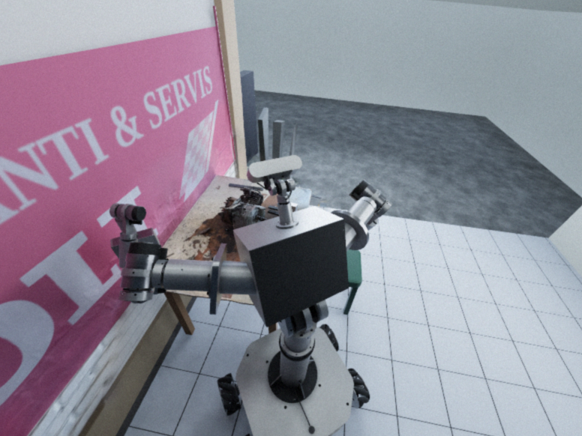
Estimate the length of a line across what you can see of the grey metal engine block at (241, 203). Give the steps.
Real span ≈ 24.7 cm
Edges: (227, 224), (251, 189)
Span in the image = √((251 - 227)² + (224 - 189)²) = 42 px
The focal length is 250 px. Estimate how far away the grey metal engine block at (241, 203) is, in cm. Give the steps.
Depth = focal length × real span / span in the image = 250 × 24.7 / 42 = 147.0 cm
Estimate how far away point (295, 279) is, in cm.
70.4
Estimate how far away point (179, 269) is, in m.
0.652
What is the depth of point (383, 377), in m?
1.576
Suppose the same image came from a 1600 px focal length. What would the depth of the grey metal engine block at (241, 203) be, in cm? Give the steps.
Depth = focal length × real span / span in the image = 1600 × 24.7 / 42 = 941.0 cm
